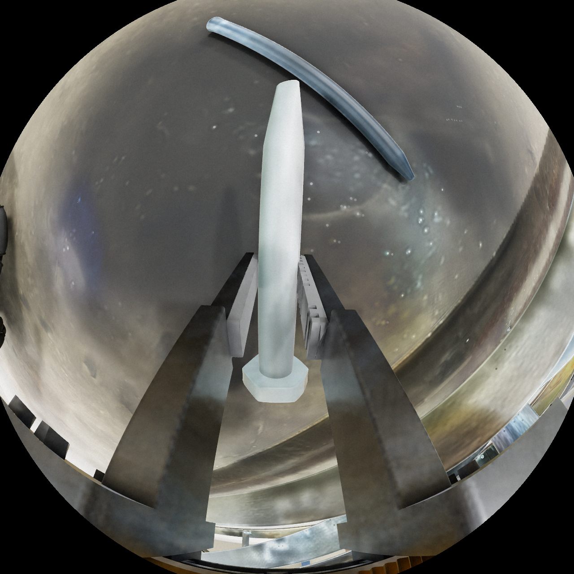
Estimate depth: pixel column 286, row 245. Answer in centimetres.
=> 8.0
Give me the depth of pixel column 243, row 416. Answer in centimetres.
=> 20.3
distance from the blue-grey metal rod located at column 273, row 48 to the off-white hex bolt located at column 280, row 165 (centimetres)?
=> 12.1
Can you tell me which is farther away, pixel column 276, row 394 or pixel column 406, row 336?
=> pixel column 406, row 336
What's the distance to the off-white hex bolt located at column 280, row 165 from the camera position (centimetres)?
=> 7.1
